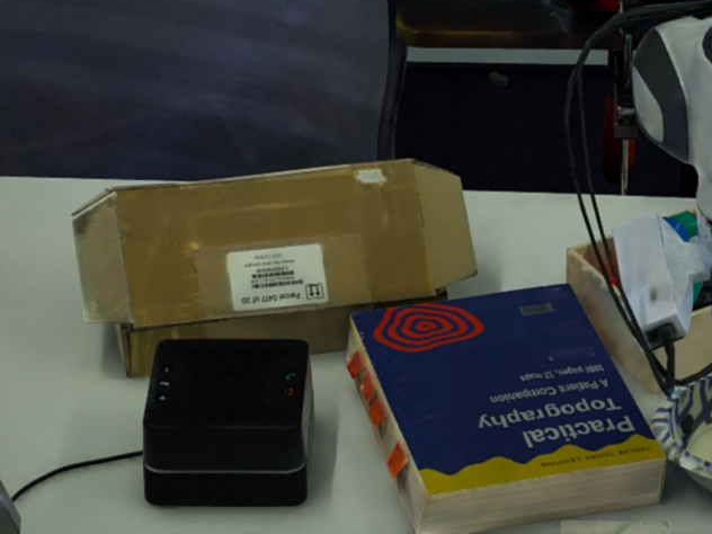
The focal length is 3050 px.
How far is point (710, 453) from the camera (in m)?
2.316
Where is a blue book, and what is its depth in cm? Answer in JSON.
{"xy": [550, 391], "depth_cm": 231.5}
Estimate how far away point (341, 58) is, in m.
2.829
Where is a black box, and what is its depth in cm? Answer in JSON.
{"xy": [207, 427], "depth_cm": 223.5}
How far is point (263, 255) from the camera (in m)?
2.425
